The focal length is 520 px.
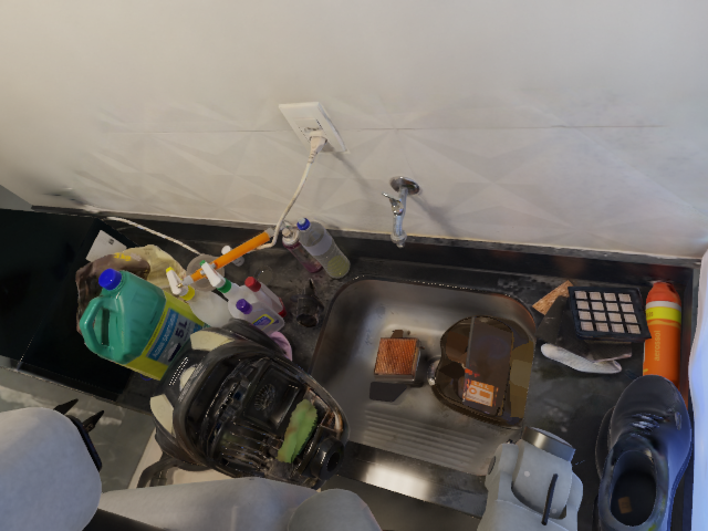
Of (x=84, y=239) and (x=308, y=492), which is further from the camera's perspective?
(x=84, y=239)

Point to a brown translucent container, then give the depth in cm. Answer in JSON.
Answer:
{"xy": [486, 357], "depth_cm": 119.8}

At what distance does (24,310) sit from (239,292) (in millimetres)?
484

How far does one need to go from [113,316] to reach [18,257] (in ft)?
1.205

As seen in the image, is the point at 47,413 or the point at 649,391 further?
the point at 649,391

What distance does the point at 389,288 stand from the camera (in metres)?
1.322

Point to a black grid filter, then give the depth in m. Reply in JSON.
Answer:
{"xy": [591, 311], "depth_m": 0.988}

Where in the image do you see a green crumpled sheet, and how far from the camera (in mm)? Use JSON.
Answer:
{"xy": [289, 450], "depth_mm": 1066}

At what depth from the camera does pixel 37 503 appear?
0.389 metres

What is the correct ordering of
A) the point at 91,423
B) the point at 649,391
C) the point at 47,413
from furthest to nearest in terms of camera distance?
1. the point at 91,423
2. the point at 649,391
3. the point at 47,413

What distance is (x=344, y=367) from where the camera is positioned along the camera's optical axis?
138.0 centimetres

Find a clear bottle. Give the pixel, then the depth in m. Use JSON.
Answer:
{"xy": [320, 243], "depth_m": 1.168}

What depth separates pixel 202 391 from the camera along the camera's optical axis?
3.392ft

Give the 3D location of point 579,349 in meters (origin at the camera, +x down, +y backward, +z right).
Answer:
(0.158, -0.987, 0.426)

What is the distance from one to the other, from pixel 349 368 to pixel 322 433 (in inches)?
16.43

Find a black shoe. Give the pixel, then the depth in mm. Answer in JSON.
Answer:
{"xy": [642, 449], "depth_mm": 728}

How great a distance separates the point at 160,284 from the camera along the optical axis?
130.7 centimetres

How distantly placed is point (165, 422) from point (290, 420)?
249 millimetres

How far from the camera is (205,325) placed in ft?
4.381

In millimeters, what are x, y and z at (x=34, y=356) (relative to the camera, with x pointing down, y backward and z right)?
(200, -1145, -701)

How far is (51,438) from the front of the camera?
41.4cm

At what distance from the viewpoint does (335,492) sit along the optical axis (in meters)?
0.623
